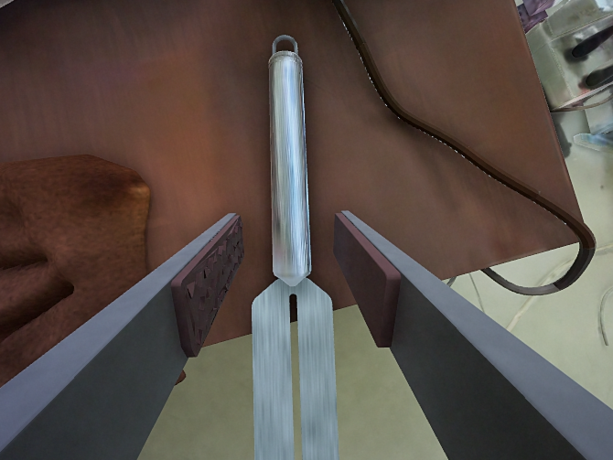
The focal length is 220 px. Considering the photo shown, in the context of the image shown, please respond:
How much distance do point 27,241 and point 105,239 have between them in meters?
0.024

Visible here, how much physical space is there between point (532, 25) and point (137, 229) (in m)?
0.513

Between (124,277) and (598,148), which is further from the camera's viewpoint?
(598,148)

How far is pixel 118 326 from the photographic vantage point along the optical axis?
3.0 centimetres

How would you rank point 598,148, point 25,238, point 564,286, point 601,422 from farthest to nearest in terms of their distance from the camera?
point 598,148
point 564,286
point 25,238
point 601,422

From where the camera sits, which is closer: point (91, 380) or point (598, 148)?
point (91, 380)

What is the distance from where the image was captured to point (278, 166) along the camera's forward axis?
0.327 ft

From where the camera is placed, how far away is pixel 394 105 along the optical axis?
0.369 feet

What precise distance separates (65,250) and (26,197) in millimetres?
25

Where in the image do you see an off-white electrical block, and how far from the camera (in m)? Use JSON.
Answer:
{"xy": [588, 61], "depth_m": 0.255}

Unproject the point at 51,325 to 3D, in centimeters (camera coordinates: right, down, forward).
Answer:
(-10.1, 3.7, 8.3)

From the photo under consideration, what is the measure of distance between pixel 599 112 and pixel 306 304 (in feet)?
1.514

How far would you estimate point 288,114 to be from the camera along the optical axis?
10.0 cm

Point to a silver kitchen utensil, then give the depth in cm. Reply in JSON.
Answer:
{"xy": [269, 304], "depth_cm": 10.1}

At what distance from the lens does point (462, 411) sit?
0.098 feet

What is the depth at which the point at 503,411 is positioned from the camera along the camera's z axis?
0.024 m

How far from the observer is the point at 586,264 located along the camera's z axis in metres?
0.112

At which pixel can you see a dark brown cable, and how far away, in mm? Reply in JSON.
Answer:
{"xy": [514, 183], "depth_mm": 100}

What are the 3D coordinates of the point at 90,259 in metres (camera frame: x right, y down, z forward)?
(-0.090, 0.012, 0.087)

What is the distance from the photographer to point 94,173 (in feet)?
0.310
